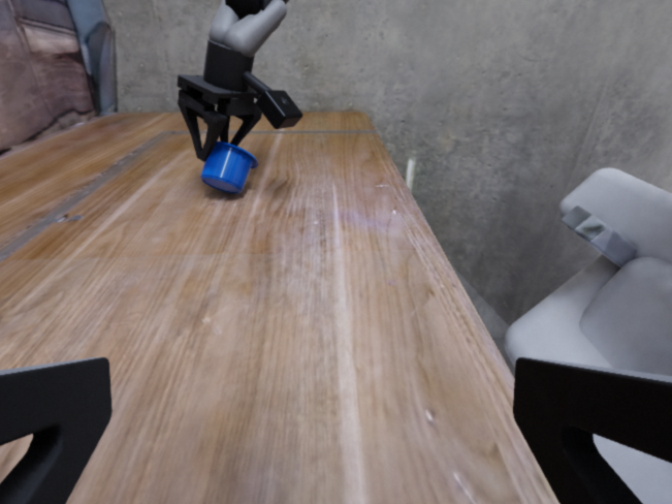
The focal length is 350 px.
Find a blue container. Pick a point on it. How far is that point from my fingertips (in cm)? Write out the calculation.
Where the fingertips would meet: at (312, 386), depth ≈ 7.8 cm
Blue container: at (231, 165), depth ≈ 45.9 cm
Ahead = object depth - fingertip depth = 45.9 - 7.8 = 38.1 cm
Right of the fingertips ≈ -10.5 cm
Down from the fingertips ≈ -10.9 cm
Straight-line distance = sqrt(ahead^2 + right^2 + down^2) = sqrt(38.1^2 + (-10.5)^2 + (-10.9)^2) = 41.0 cm
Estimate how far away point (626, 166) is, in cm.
103.8
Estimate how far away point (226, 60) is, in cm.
40.5
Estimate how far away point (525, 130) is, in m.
1.002
